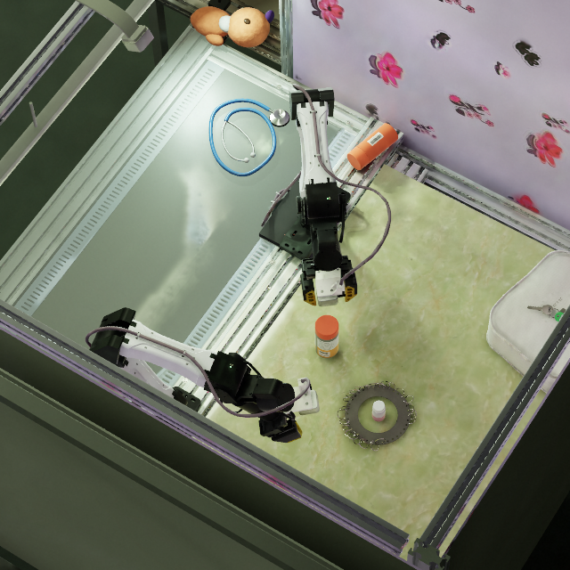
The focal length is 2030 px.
1. Could you estimate how far the jar at 329,351 is from the camera (m)? Format: JSON
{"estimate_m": 4.37}
2. Could you estimate how far the spot at 509,380 is from the camera (m)? Format: JSON
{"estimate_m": 4.37}
3. Could you estimate how far the orange plush toy at 256,30 is from the camera (m)? Format: JSON
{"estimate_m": 4.73}
4. Could you estimate how far the grey ring at 368,392 is from the camera (m)? Format: JSON
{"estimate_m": 4.35}
5. Could you estimate how far the spot at 12,314 is from the camera (m)? Format: JSON
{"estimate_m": 3.34}
6. Could you estimate how far the stethoscope at 282,117 is from the camera (m)? Format: JSON
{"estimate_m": 4.68}
7. what is distance of the orange bottle at 374,148 to the camera
[m] Format: JSON
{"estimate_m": 4.61}
8. Find the distance between the spot at 73,356 and the camera. [m] Format: JSON
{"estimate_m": 3.29}
